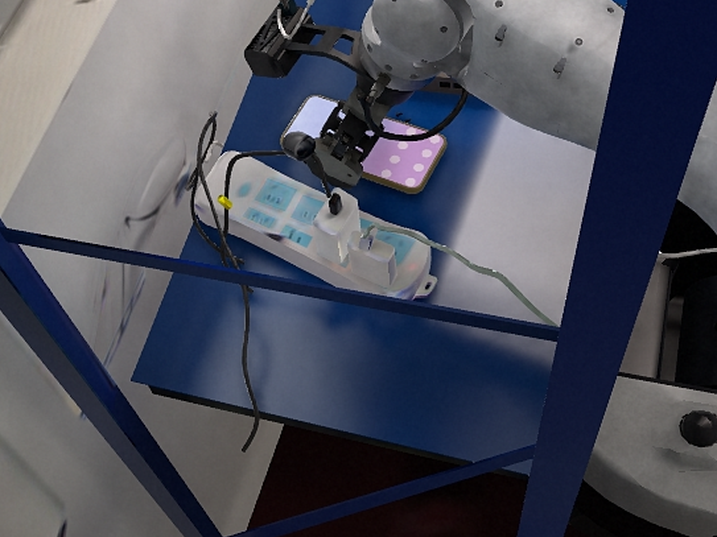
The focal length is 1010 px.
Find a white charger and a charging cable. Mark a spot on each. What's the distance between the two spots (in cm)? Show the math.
White charger: pixel (334, 230), depth ~ 87.9 cm
Charging cable: pixel (367, 231), depth ~ 84.7 cm
Gap across the image ~ 2.6 cm
Depth gap = 87.9 - 84.7 = 3.2 cm
Total distance = sqrt(gap across the image**2 + depth gap**2) = sqrt(2.6**2 + 3.2**2) = 4.1 cm
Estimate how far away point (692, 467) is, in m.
1.190
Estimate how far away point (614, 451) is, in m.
1.237
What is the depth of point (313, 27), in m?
0.900
